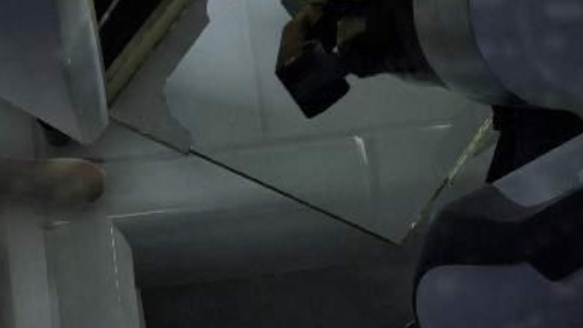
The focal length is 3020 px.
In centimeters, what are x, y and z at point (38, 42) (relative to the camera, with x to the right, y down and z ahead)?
(-11.5, -5.5, 137.5)

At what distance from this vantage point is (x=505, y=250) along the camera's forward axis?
3.627ft

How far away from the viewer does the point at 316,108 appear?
1328 mm

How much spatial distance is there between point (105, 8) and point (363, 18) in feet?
0.66

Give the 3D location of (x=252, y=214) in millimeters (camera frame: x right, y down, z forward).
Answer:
(-19, 25, 1471)

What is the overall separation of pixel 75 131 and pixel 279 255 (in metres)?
0.13

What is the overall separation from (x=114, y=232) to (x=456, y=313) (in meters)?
0.36

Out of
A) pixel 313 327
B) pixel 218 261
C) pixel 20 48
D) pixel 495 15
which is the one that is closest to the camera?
pixel 495 15

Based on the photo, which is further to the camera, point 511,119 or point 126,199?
point 126,199

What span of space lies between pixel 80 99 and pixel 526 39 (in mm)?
307

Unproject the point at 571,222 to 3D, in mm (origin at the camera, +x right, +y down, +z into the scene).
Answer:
(99, 21, 1069)

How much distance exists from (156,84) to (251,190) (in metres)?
0.07

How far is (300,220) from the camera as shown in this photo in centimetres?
147.4

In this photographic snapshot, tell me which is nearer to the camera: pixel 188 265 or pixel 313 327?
pixel 188 265

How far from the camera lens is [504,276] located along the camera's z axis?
111.1 cm

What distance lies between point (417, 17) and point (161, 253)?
28.8 centimetres

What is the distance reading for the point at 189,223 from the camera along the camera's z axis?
4.823 feet

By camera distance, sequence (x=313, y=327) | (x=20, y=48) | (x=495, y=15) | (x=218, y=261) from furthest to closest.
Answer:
(x=313, y=327), (x=218, y=261), (x=20, y=48), (x=495, y=15)

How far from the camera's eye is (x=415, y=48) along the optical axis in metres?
1.26

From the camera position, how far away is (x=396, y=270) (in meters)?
1.55

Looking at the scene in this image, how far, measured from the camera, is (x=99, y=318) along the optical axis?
1441 millimetres

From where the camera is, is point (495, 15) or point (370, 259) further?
point (370, 259)

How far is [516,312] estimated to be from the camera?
111.1cm
